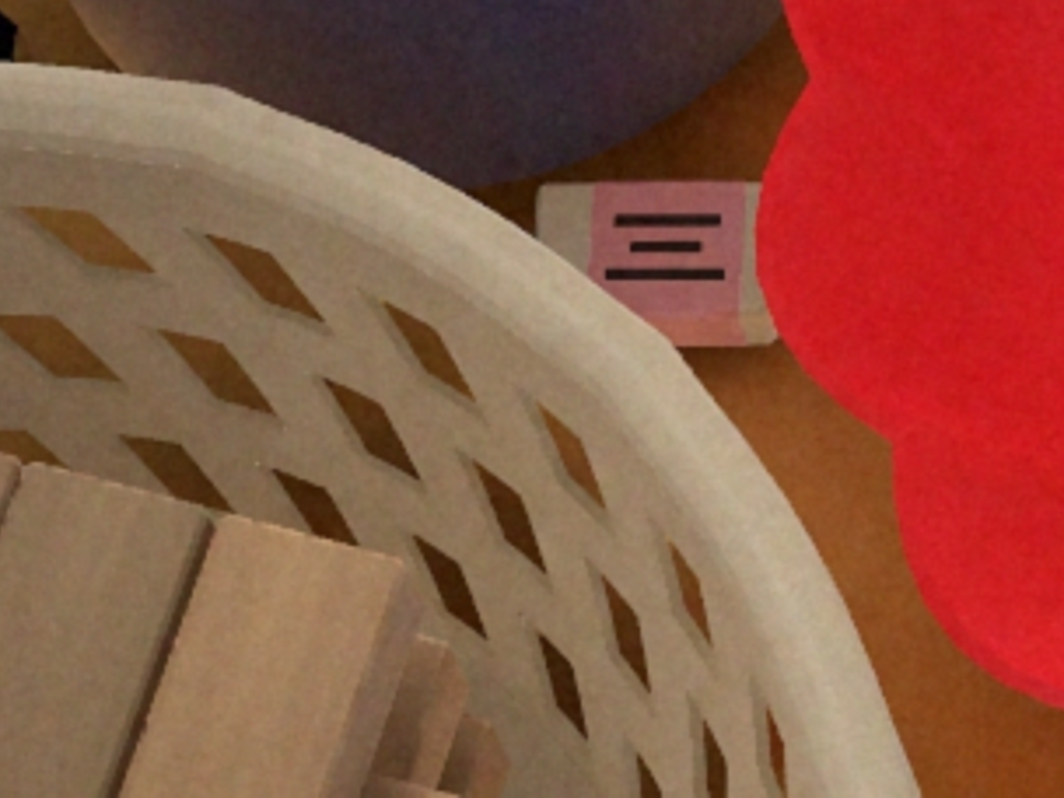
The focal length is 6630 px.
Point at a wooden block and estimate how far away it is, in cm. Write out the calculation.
Pixel: (288, 645)
Opposite edges: (174, 647), (384, 721)
Apparent size = √((384 − 174)² + (721 − 647)²) = 223 px
True size ≈ 2.5 cm
Depth = focal length × true size ÷ apparent size = 6630 × 2.5 ÷ 223 = 74.3 cm
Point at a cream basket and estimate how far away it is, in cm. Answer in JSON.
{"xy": [379, 215], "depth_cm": 76.0}
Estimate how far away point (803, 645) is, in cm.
73.5
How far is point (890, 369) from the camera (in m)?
0.781
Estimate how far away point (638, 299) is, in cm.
82.5
